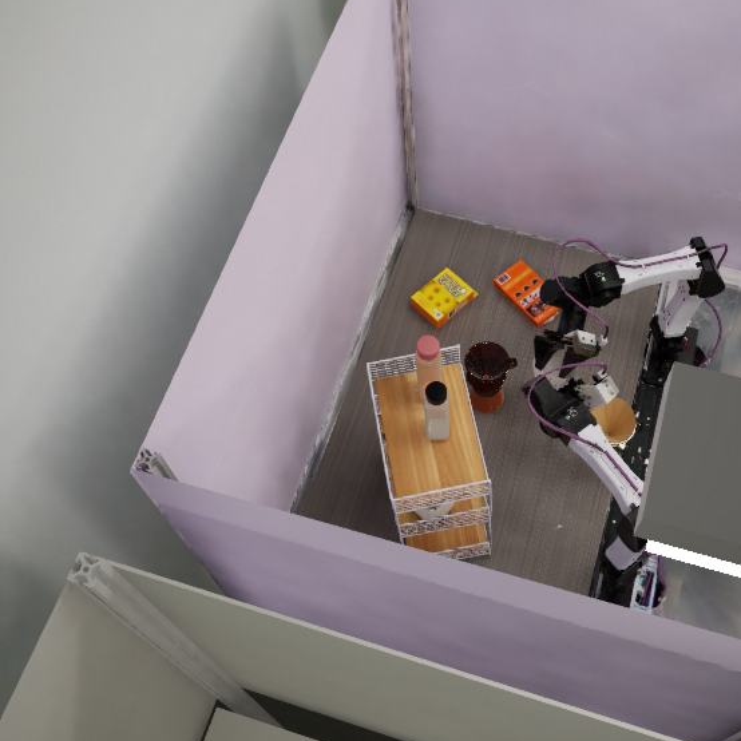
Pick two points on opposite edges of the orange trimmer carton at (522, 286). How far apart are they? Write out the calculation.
Actual span ≈ 18.2 cm
Opposite edges: (505, 270), (553, 316)
Span in pixels = √((553 - 505)² + (316 - 270)²) = 66 px
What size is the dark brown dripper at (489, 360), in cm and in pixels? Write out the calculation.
Actual span ≈ 12.1 cm
Opposite edges: (473, 387), (500, 345)
Span in pixels = √((500 - 473)² + (387 - 345)²) = 50 px
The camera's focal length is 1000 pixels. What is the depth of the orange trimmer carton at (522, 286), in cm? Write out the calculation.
Distance from the camera = focal length · actual span / span in pixels = 1000 · 18.2 / 66 = 275.8 cm
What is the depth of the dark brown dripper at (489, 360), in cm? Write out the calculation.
Distance from the camera = focal length · actual span / span in pixels = 1000 · 12.1 / 50 = 242.0 cm
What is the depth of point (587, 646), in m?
1.59
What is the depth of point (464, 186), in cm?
274.4
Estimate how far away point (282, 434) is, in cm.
220.2
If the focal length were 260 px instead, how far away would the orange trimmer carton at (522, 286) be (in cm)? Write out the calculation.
Distance from the camera = focal length · actual span / span in pixels = 260 · 18.2 / 66 = 71.7 cm
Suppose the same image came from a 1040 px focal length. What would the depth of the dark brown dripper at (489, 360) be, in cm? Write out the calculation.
Distance from the camera = focal length · actual span / span in pixels = 1040 · 12.1 / 50 = 251.7 cm
